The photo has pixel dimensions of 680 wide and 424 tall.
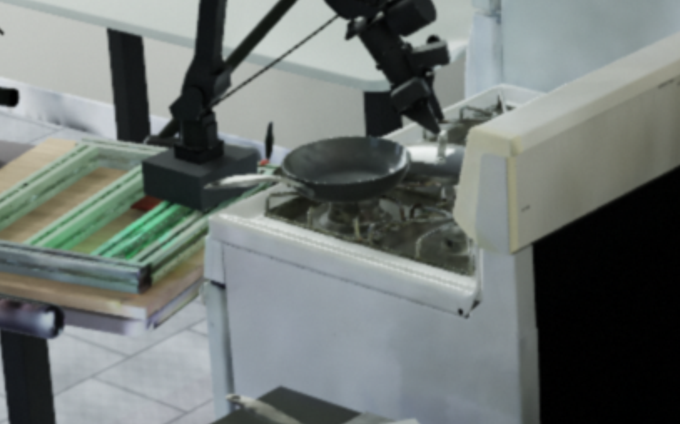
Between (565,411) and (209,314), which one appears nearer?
(565,411)

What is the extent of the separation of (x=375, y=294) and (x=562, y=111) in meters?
0.43

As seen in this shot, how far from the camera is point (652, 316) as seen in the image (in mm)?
4194

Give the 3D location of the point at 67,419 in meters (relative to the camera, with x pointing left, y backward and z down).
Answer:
(0.581, -5.719, 0.444)

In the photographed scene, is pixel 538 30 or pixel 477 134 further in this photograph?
pixel 538 30

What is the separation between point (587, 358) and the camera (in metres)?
4.08

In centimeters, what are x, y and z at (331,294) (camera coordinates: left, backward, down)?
(1.3, -415.8, 12.8)

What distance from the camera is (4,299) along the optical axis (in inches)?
169.69

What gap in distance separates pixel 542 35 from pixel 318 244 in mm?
791

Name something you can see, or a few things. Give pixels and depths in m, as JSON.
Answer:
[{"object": "frying pan", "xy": [366, 171], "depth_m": 4.366}]

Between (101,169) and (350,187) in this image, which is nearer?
(350,187)

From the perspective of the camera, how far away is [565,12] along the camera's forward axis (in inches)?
185.27

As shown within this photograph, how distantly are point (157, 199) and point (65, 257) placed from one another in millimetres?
353

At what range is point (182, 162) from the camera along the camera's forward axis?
4.57 meters

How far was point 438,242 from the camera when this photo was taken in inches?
166.51

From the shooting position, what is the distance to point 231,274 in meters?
4.30

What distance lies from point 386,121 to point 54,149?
3.792 feet

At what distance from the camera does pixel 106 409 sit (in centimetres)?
575.4
